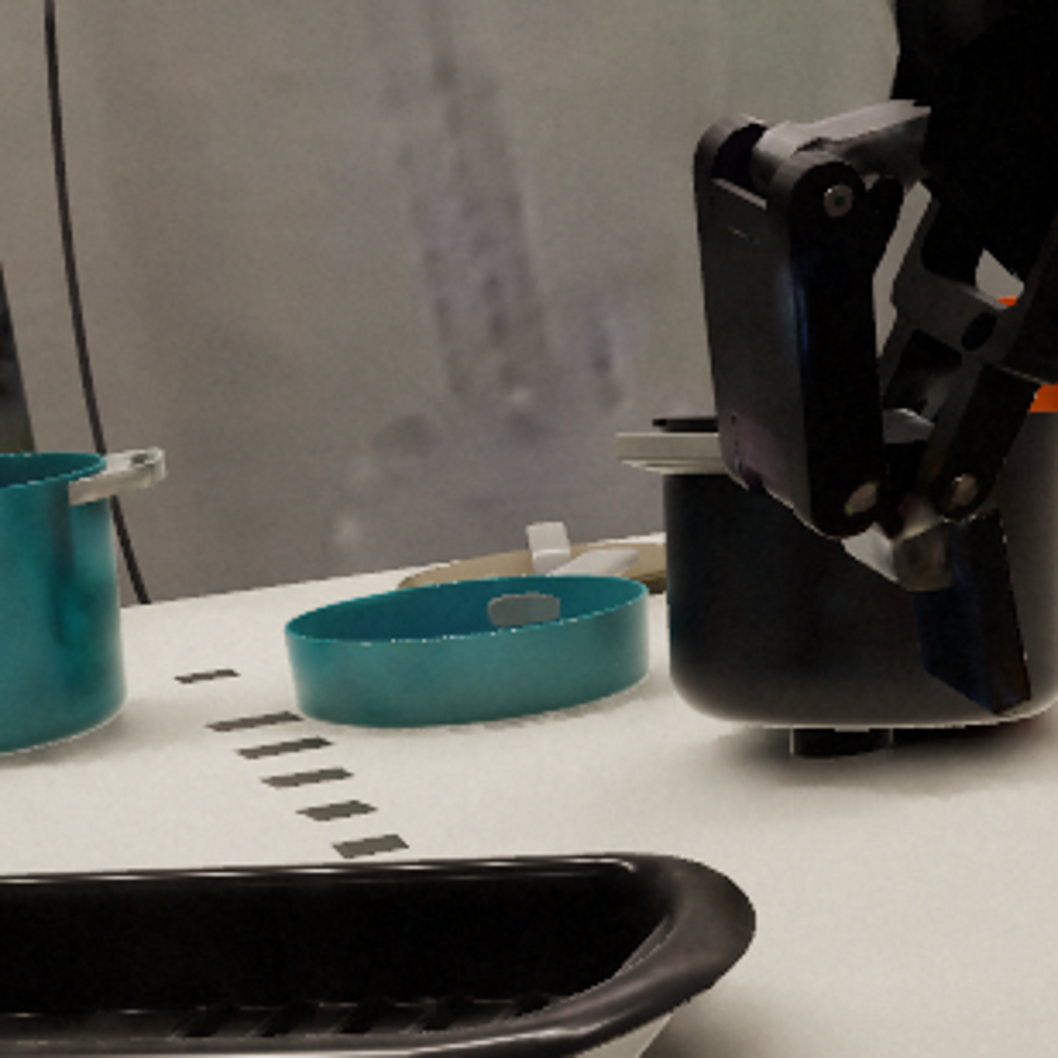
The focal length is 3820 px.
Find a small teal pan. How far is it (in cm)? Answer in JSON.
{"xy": [448, 654], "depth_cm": 111.4}
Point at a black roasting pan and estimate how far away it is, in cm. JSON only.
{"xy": [166, 973], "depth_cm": 82.0}
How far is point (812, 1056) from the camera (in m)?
0.74
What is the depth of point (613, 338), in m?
1.76
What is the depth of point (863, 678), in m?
0.98
